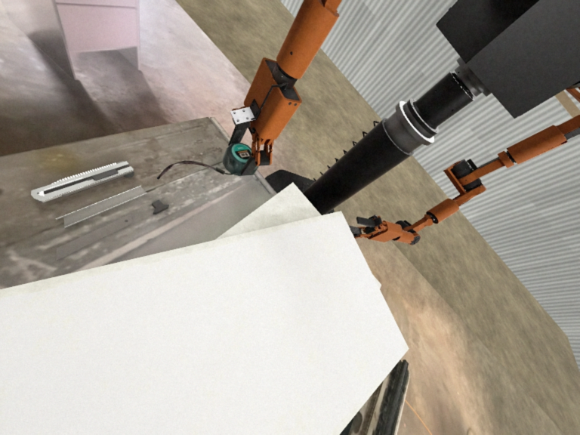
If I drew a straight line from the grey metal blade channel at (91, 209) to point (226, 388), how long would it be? 379 mm
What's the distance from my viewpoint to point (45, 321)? 263 mm
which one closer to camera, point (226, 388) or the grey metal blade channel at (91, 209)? Point (226, 388)
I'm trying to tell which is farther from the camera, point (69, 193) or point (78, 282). Point (69, 193)
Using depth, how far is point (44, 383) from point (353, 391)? 475 mm
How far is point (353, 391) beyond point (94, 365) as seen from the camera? 161 mm
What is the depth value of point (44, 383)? 243 mm
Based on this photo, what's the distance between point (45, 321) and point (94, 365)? 80 mm
